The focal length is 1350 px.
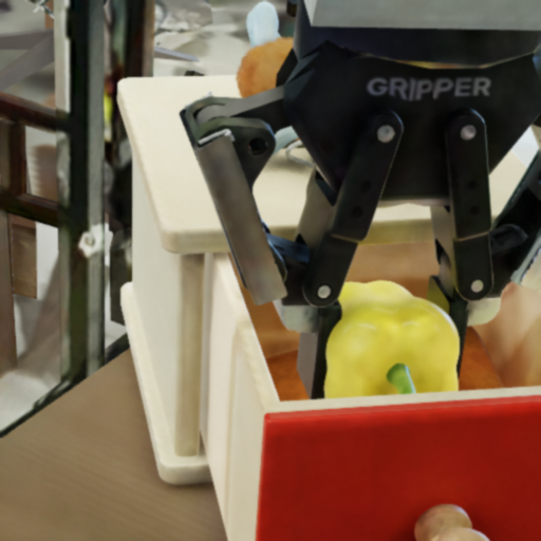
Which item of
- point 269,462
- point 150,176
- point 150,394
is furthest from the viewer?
point 150,394

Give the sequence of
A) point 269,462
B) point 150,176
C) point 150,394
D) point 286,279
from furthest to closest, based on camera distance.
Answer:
point 150,394, point 150,176, point 286,279, point 269,462

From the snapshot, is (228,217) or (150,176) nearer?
(228,217)

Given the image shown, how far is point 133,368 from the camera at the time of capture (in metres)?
0.587

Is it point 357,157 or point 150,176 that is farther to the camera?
point 150,176

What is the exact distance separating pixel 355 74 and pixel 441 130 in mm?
34

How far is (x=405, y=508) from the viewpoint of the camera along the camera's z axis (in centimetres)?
41.1

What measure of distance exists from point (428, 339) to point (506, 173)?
114mm

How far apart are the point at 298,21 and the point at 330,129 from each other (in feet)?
0.108

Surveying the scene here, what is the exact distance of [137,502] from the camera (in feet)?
1.651

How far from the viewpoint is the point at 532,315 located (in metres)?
0.471

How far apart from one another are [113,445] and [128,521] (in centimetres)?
4.9

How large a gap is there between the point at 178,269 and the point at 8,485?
10.9 centimetres

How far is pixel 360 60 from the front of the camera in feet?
1.286

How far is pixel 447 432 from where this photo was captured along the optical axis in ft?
1.311

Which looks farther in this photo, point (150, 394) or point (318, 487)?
point (150, 394)

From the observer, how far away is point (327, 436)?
15.40 inches

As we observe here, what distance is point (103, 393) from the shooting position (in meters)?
0.568

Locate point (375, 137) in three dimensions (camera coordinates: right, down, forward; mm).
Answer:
(31, -39, 398)

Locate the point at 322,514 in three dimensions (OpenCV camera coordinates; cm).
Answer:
(1.6, 7.3, 40.6)

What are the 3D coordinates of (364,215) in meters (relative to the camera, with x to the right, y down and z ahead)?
(0.028, -0.017, 0.409)

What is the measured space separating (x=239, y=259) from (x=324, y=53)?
0.068 metres

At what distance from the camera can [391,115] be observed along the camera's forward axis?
1.302ft
